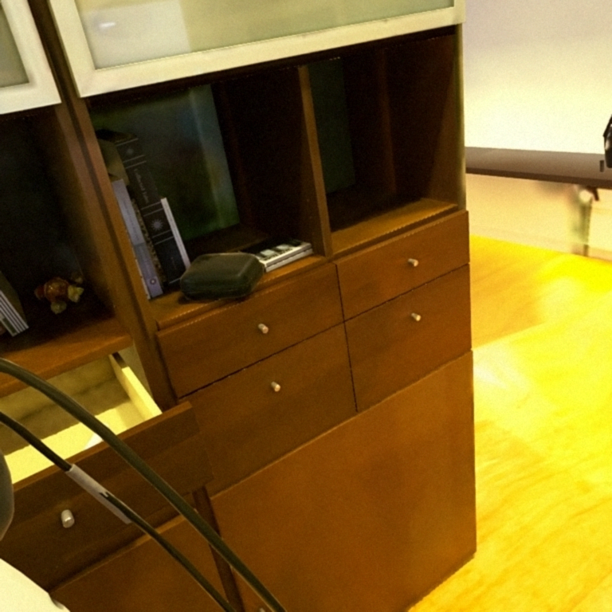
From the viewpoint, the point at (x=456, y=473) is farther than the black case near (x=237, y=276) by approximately 54cm.
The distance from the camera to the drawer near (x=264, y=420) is 102cm.
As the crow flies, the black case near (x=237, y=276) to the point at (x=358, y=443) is 51cm.
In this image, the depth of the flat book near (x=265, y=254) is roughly 102cm.
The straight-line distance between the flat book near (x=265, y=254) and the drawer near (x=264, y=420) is 31cm.
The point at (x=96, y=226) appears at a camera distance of 77cm.
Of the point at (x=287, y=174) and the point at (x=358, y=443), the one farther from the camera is the point at (x=358, y=443).
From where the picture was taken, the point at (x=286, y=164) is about 100cm away.
